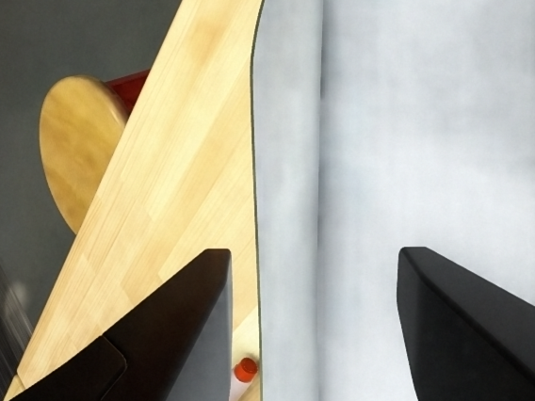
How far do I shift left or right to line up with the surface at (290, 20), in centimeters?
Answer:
left: 0.4 cm
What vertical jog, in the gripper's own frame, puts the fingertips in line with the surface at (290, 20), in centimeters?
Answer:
up: 3.8 cm
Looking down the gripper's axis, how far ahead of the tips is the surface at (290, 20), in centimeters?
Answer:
about 2.2 cm
